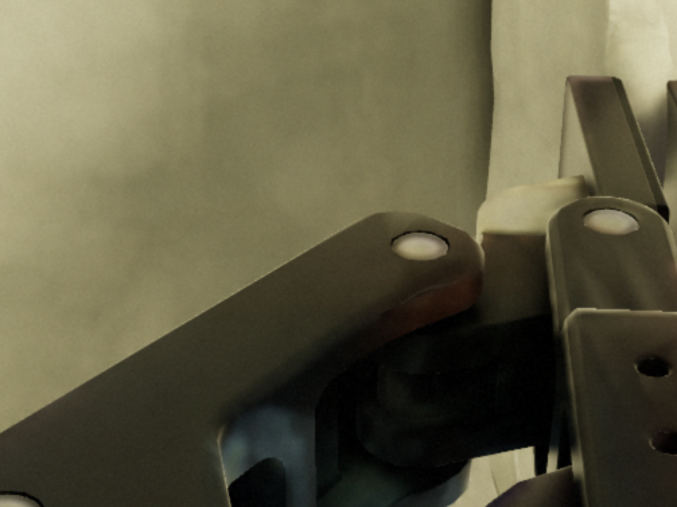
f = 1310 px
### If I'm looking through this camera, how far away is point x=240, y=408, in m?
0.099

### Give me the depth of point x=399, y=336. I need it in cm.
11.4

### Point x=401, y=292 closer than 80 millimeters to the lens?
no

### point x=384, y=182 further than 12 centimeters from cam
yes

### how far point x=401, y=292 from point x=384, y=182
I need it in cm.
13.9

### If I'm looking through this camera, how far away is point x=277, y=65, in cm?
24.1

